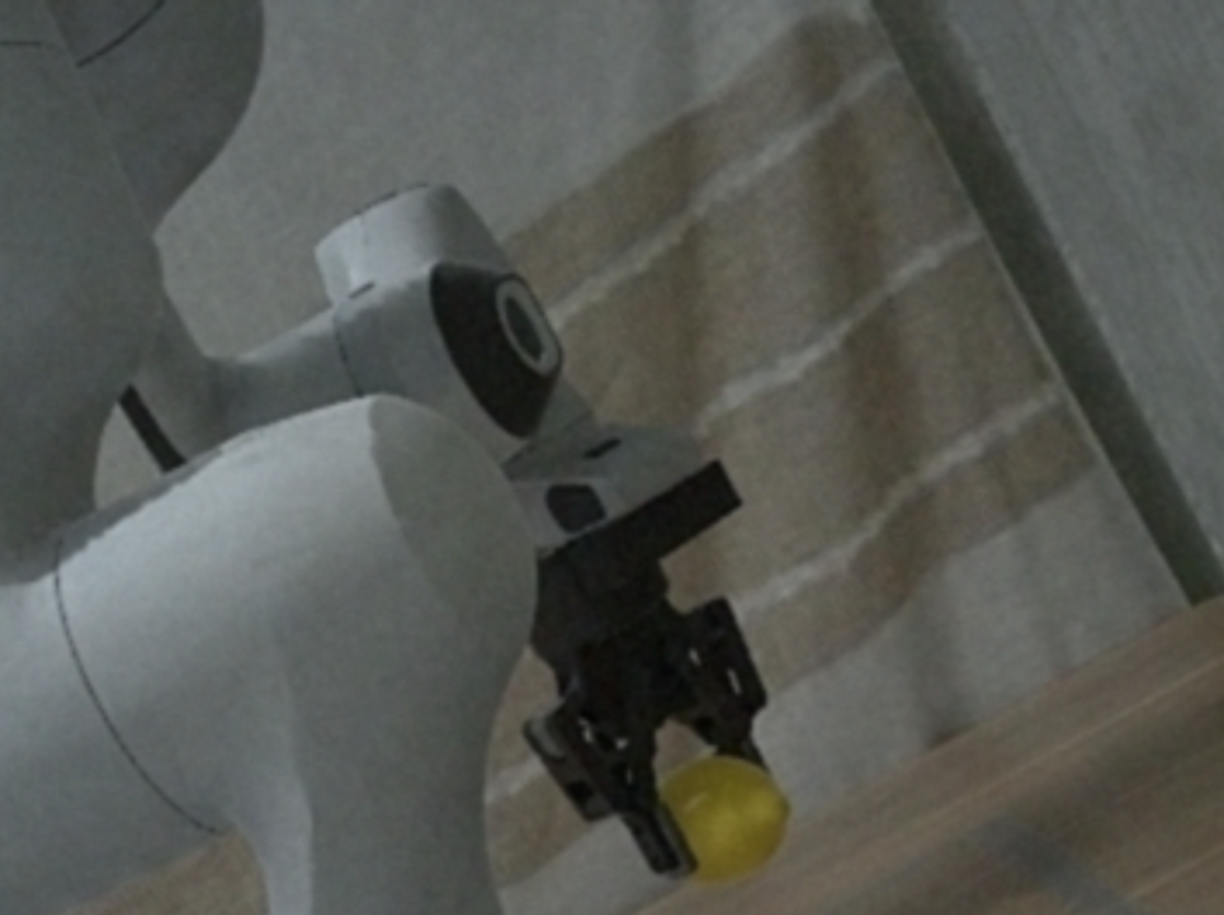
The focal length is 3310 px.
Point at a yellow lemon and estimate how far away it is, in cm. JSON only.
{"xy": [747, 837], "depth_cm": 158.9}
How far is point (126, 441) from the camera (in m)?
1.951
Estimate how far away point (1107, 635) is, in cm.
204.2
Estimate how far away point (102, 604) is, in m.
1.002
